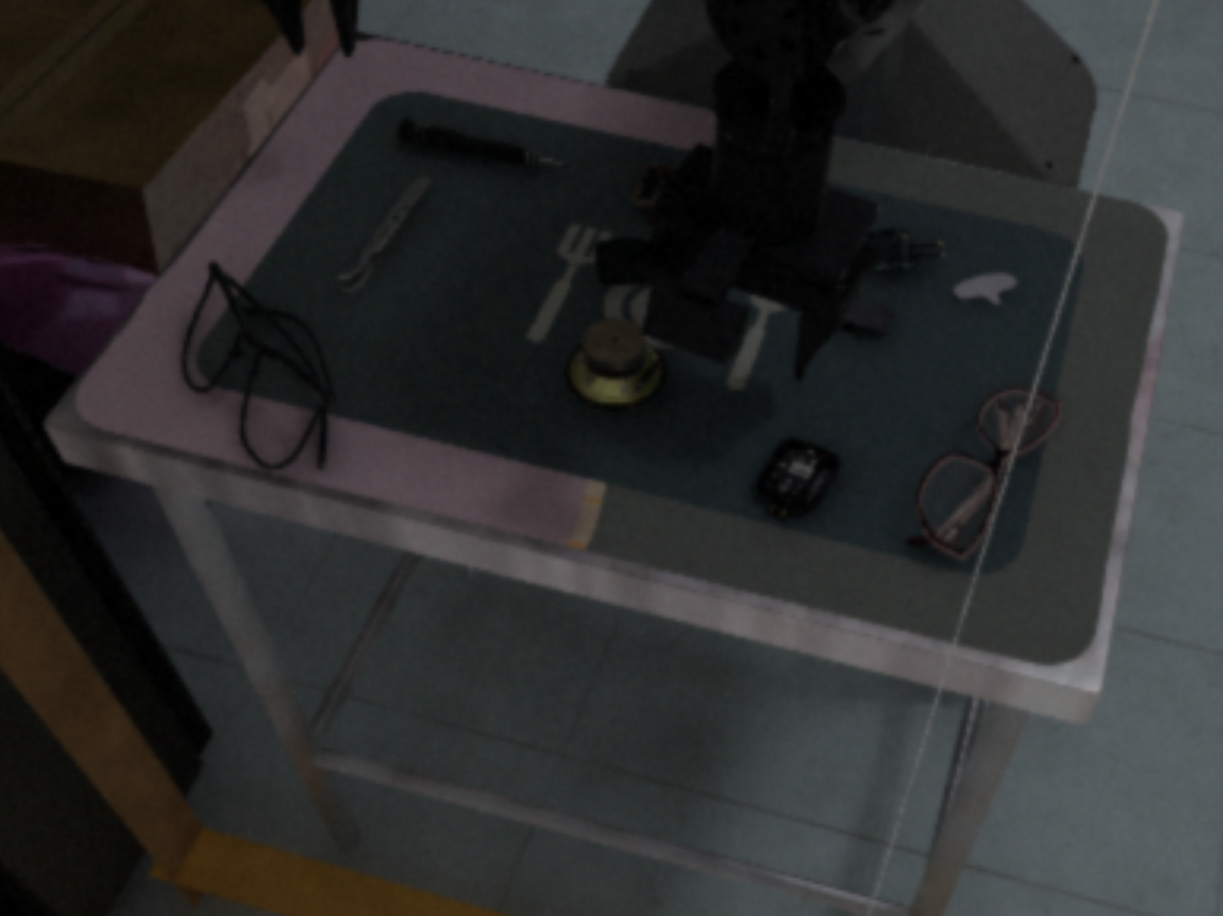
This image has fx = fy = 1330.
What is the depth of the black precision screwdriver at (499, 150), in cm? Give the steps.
True size ≈ 10.6 cm
Opposite edges: (399, 128), (557, 164)
Apparent size = sqrt((557 - 399)^2 + (164 - 128)^2) = 162 px
Distance = focal length * true size / apparent size = 1330 * 10.6 / 162 = 87.0 cm
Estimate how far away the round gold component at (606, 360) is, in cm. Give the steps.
True size ≈ 5.1 cm
Opposite edges: (583, 337), (647, 402)
Apparent size = sqrt((647 - 583)^2 + (402 - 337)^2) = 91 px
Distance = focal length * true size / apparent size = 1330 * 5.1 / 91 = 74.5 cm
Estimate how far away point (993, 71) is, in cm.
127.6
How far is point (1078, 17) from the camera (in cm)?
205.9
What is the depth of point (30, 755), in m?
1.014
